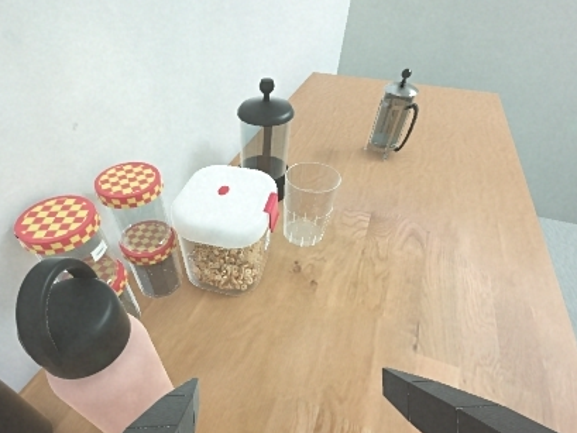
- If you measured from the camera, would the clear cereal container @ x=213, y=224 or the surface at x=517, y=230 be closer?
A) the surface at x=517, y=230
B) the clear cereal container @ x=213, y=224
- B) the clear cereal container @ x=213, y=224
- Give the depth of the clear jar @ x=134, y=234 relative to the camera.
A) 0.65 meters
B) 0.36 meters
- B) 0.36 meters
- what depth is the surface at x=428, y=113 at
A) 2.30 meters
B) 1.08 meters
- B) 1.08 meters
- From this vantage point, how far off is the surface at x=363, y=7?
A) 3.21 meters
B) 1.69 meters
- B) 1.69 meters
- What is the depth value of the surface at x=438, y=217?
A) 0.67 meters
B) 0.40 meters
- A) 0.67 meters
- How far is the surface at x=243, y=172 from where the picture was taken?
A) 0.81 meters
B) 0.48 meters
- B) 0.48 meters
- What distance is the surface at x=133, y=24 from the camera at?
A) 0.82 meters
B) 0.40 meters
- B) 0.40 meters
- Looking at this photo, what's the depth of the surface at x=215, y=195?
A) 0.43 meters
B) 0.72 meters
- A) 0.43 meters
